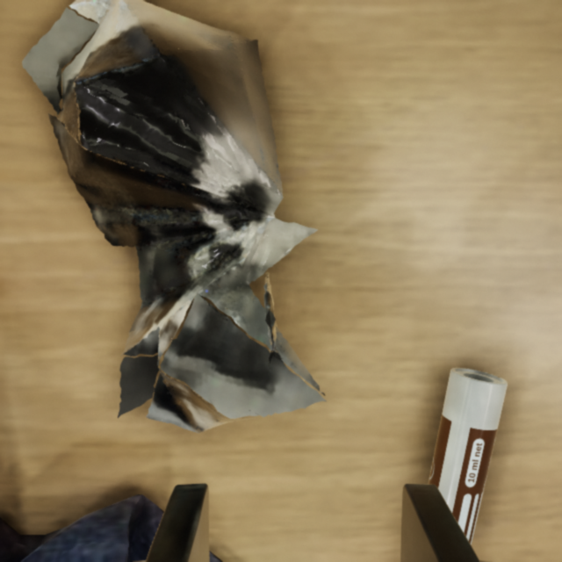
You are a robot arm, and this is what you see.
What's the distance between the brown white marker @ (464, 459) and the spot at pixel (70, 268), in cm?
Approximately 14.2 centimetres.
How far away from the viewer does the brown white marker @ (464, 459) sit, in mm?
It's roughly 192 millimetres from the lens.
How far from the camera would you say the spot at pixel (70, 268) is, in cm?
It's 20.1 centimetres away.
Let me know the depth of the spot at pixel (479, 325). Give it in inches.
Depth: 8.1 inches.
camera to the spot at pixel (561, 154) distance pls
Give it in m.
I'd say 0.200 metres.
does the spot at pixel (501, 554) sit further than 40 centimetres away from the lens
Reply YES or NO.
NO.
